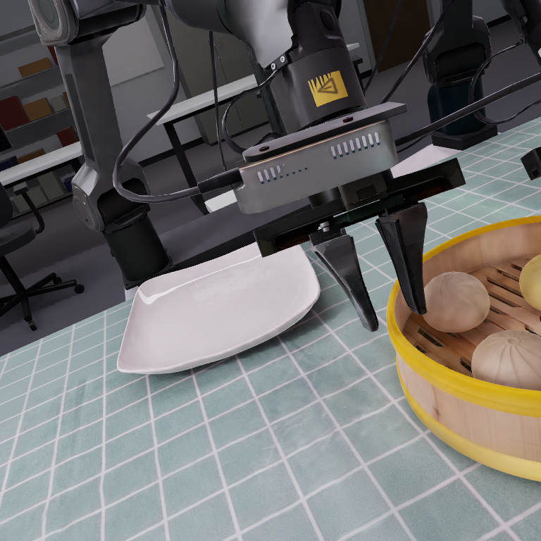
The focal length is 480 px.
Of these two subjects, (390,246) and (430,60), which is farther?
(430,60)

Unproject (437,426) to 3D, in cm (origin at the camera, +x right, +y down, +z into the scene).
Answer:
(11.1, 10.4, 32.3)

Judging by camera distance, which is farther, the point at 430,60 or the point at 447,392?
the point at 430,60

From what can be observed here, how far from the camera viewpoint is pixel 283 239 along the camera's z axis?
32.8 cm

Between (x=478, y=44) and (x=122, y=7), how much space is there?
56.3 centimetres

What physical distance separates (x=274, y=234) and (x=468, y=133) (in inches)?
24.90

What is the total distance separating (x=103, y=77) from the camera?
0.564m

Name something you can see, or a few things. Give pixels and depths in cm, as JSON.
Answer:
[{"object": "white plate", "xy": [172, 313], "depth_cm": 61.2}]

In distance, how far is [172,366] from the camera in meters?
0.474

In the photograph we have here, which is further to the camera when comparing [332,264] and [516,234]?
[516,234]

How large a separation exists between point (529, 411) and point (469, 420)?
0.136 feet

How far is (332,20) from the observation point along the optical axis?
309mm

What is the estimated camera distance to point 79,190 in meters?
0.644

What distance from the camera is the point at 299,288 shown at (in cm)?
56.1

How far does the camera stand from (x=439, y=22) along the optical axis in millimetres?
473

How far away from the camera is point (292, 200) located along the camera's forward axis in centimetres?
24.8

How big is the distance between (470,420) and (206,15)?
32.4cm

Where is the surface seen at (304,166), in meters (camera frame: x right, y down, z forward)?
(0.017, -0.052, 0.242)
